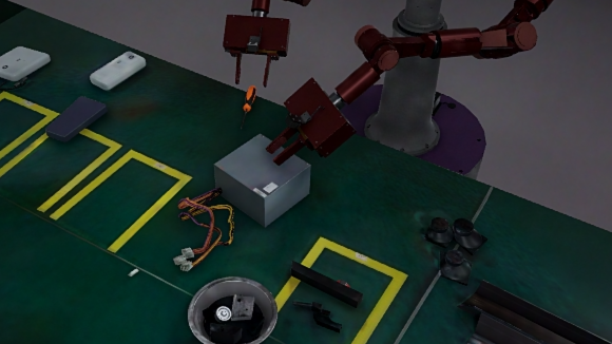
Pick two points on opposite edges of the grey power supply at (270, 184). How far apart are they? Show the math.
Actual size ≈ 18.0 cm
Opposite edges: (228, 154), (296, 202)
Apparent size = √((296 - 228)² + (202 - 154)²) = 83 px
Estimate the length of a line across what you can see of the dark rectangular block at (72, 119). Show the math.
Actual size ≈ 15.6 cm
Opposite edges: (49, 137), (97, 101)
Apparent size = √((97 - 49)² + (137 - 101)²) = 60 px
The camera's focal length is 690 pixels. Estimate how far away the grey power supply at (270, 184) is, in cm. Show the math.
Distance = focal length · actual size / apparent size = 690 · 18.0 / 83 = 149.6 cm
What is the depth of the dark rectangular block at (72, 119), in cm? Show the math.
Distance = focal length · actual size / apparent size = 690 · 15.6 / 60 = 179.4 cm
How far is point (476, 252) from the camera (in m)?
1.397
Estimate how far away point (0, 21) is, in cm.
208.4
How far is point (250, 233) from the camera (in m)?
1.451
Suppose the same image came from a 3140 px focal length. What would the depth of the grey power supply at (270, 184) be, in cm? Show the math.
Distance = focal length · actual size / apparent size = 3140 · 18.0 / 83 = 681.0 cm
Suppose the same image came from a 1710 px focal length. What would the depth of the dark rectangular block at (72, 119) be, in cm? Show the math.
Distance = focal length · actual size / apparent size = 1710 · 15.6 / 60 = 444.6 cm
